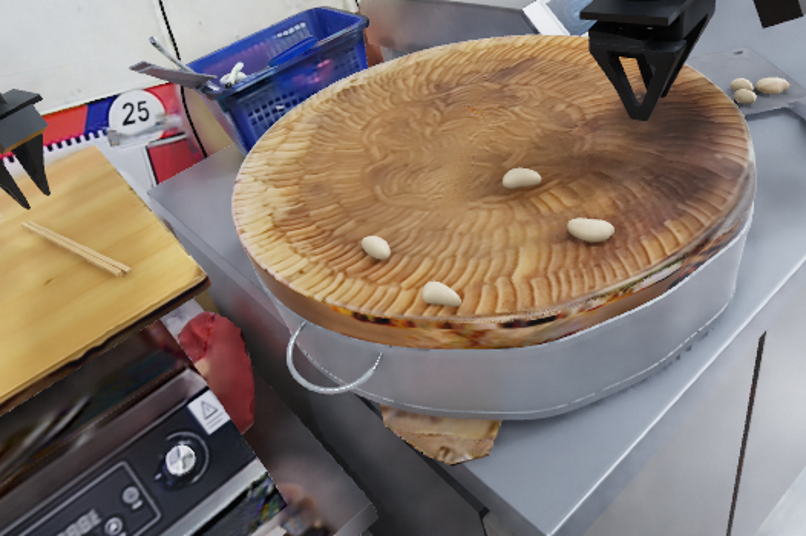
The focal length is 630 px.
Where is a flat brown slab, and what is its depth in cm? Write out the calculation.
Location: (477, 434)
Endpoints: (390, 431), (493, 444)
Apparent size = sqrt((493 - 390)^2 + (444 - 431)^2) = 104 px
Actual size ≈ 8.6 cm
Distance = focal length * actual size / apparent size = 630 * 8.6 / 104 = 52.1 cm
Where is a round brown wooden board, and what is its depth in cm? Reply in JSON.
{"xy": [423, 135], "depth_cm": 64.7}
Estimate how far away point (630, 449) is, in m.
0.47
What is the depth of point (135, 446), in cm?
67.4
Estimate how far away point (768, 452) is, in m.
0.85
